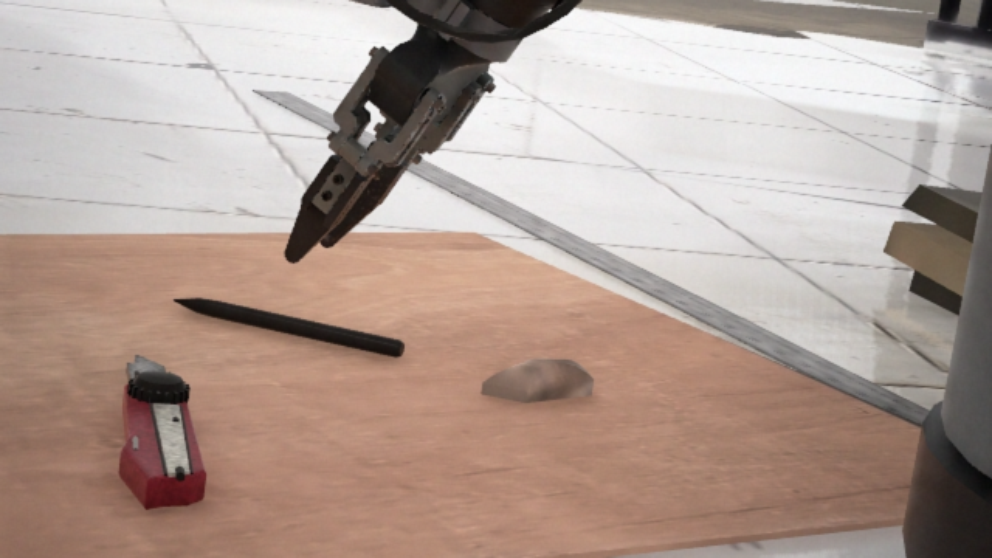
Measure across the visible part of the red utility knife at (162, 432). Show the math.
Real size ≈ 2.9 cm
Edge pixels: (124, 432), (194, 432)
Size in pixels = 194 − 124 = 70 px
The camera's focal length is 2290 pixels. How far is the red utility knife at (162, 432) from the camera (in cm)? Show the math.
Depth = focal length × real size / size in pixels = 2290 × 2.9 / 70 = 94.9 cm
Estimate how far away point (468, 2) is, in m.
1.063
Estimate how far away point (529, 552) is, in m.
0.881
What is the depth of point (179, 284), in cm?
121.8
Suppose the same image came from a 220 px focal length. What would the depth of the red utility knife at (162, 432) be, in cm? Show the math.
Depth = focal length × real size / size in pixels = 220 × 2.9 / 70 = 9.1 cm
